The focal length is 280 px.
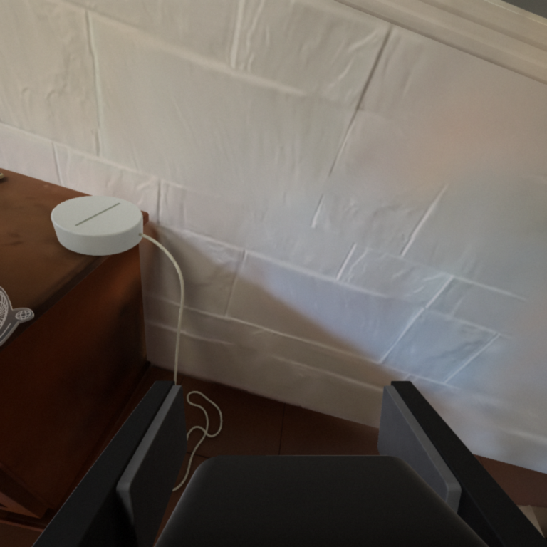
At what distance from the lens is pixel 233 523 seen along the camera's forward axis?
0.063 ft

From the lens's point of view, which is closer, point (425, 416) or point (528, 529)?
point (528, 529)

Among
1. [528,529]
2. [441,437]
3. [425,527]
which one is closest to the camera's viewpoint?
[425,527]

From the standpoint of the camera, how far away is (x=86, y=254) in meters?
0.349

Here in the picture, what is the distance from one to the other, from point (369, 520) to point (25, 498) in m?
0.605

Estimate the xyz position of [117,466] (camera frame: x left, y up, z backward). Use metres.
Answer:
(0.036, -0.045, -0.064)

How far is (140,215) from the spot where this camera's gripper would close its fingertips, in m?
0.369

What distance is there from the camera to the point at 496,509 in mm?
55

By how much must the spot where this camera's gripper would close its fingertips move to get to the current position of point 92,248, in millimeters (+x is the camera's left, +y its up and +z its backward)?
(228, 82, -244)

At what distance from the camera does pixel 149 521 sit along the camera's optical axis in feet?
0.229

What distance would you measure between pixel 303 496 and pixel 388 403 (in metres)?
0.081

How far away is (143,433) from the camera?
74 millimetres

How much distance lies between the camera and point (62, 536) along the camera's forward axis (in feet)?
0.165

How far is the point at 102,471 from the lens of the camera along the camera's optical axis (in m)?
0.063

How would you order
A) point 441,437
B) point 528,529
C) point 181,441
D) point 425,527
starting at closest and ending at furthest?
point 425,527
point 528,529
point 441,437
point 181,441

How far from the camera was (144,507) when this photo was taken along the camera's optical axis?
0.067 metres

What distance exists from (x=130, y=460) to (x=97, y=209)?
391mm

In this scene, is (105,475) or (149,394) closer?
(105,475)

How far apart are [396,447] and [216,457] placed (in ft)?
0.261

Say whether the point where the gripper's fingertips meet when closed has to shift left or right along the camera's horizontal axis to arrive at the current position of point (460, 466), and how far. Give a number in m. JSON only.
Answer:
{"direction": "right", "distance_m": 0.040}

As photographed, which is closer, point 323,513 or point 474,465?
point 323,513

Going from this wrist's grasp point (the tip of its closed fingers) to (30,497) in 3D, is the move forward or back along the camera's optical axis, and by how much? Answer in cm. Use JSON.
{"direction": "forward", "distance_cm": 31.0}

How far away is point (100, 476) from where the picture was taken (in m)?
0.061

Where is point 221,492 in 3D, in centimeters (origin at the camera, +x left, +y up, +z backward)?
(0.4, -1.8, -2.3)

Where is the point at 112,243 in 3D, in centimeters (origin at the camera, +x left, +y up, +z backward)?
(20.4, 3.8, -34.9)

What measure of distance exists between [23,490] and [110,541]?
519 mm
